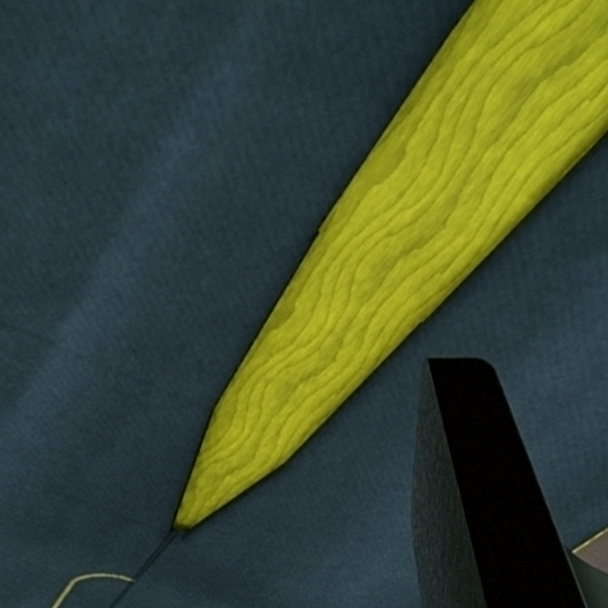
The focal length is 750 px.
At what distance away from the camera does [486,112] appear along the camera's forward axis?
0.192 m

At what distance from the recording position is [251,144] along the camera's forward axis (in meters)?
0.199

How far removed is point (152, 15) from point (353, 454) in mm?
168

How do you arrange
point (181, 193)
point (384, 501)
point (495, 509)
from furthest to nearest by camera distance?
point (384, 501) → point (181, 193) → point (495, 509)

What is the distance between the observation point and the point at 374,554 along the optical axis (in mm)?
322

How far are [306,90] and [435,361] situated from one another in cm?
13.6

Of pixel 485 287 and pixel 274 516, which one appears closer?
pixel 485 287

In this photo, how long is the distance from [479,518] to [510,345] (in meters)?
0.196

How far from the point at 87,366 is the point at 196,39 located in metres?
0.126

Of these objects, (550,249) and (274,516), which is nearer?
(550,249)

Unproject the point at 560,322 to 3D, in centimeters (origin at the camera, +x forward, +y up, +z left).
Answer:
(22.8, -0.6, -7.9)

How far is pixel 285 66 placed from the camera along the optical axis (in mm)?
184

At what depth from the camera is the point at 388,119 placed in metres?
0.191

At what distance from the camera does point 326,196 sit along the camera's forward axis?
0.207m

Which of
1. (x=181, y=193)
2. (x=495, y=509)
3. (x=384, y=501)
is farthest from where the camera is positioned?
(x=384, y=501)

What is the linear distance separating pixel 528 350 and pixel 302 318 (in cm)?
7.3

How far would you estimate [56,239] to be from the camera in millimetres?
226

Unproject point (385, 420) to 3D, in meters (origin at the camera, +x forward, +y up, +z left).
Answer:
(0.265, -0.042, -0.029)

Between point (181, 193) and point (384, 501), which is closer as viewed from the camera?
point (181, 193)

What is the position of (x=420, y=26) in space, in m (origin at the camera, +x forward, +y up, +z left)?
(0.175, 0.064, -0.027)

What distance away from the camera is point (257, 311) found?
9.32 inches

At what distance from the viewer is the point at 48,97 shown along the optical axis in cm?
19.6

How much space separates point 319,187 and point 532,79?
6.0cm
